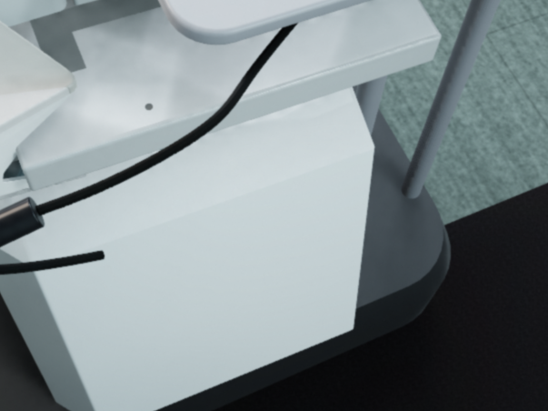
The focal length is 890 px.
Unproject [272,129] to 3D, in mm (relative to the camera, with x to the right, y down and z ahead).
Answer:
(-2, -67, 780)

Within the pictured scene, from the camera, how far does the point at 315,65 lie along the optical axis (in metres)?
0.67

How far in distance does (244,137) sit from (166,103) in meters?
0.14

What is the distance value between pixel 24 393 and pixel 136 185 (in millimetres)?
387

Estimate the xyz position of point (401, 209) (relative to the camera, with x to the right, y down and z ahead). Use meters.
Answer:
(0.168, 0.005, 1.164)

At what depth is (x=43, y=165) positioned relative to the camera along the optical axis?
619mm

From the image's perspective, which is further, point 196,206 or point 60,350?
point 60,350

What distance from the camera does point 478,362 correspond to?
1273mm

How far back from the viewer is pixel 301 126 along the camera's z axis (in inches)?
30.93

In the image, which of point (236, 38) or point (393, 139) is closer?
point (236, 38)

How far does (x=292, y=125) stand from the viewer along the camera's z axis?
2.573ft

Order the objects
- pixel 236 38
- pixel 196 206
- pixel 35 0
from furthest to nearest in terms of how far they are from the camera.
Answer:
pixel 196 206 > pixel 35 0 > pixel 236 38

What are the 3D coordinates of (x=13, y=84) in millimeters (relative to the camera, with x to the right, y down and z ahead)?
(-184, -86, 634)

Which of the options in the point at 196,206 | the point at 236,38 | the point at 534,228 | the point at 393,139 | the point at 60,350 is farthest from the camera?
the point at 534,228

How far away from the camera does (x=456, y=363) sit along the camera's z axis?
4.165 ft

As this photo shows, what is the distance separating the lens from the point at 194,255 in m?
0.81

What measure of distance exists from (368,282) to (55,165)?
572 millimetres

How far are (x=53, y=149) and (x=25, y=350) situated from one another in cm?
48.3

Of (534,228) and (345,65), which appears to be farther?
(534,228)

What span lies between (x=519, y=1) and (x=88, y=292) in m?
1.11

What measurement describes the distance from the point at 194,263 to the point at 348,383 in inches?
19.70

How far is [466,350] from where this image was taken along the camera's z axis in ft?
4.20

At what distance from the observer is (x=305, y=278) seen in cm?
92.7
